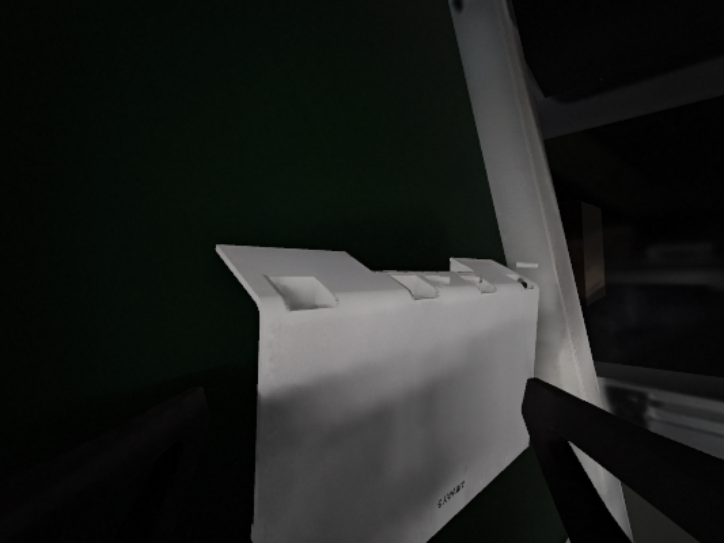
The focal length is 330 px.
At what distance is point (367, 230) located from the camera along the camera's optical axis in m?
0.19

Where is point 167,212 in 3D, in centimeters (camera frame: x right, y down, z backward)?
(-7.0, -2.2, -12.6)

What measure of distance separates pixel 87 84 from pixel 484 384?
0.755 feet

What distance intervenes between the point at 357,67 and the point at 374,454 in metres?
0.22

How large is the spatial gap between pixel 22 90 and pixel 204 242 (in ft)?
0.21

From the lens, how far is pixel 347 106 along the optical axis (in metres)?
0.20

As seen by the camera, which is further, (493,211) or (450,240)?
(493,211)

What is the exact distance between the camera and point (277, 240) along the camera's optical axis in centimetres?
15.3

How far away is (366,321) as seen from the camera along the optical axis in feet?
0.43

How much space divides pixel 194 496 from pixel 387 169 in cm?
18.9

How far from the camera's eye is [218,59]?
151 millimetres

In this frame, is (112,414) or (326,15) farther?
(326,15)

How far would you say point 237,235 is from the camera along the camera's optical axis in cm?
14.1

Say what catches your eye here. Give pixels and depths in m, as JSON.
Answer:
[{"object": "white plastic housing", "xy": [386, 395], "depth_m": 0.143}]

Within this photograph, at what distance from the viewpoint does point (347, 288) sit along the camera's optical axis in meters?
0.13

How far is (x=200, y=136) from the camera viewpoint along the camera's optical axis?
0.14m

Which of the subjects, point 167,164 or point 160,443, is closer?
point 160,443

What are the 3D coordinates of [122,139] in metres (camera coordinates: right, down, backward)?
(-0.083, -0.046, -0.121)
